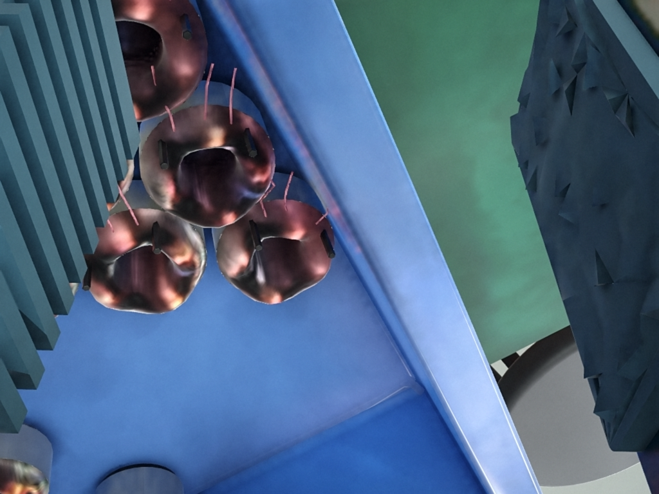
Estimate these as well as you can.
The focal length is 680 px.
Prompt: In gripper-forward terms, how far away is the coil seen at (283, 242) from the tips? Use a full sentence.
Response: Along the tool axis, the coil seen at (283, 242) sits beyond the tool tip by 9.3 cm.

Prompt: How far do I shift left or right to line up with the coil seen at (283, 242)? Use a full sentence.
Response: The off-center distance of the coil seen at (283, 242) from the gripper centerline is 1.6 cm left.

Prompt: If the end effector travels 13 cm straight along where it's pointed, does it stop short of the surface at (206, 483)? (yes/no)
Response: No.

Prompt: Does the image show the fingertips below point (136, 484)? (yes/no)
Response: No.

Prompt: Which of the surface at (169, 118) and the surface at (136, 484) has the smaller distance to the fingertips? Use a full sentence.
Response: Between the surface at (136, 484) and the surface at (169, 118), the end-of-arm tool is nearest to the surface at (169, 118).

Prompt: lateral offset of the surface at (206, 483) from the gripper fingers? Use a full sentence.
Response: Laterally, the surface at (206, 483) lies away from the gripper tips by 5.4 cm left.

